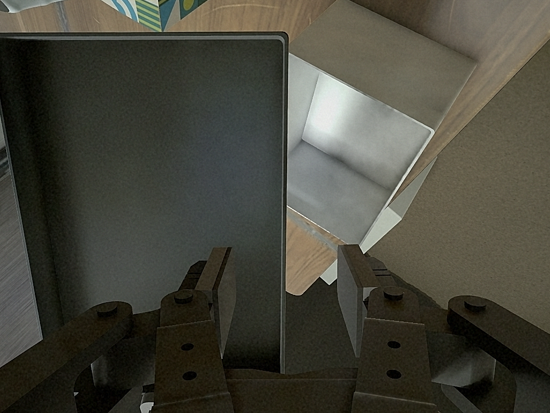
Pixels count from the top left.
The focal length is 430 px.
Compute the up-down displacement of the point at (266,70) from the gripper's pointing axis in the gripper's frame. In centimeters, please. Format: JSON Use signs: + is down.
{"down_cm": -7.1}
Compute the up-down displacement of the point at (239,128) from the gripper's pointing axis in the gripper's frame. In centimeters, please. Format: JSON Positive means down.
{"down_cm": -4.7}
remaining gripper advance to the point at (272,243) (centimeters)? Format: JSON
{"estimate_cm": 5.2}
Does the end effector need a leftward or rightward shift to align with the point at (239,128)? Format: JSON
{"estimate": "left"}
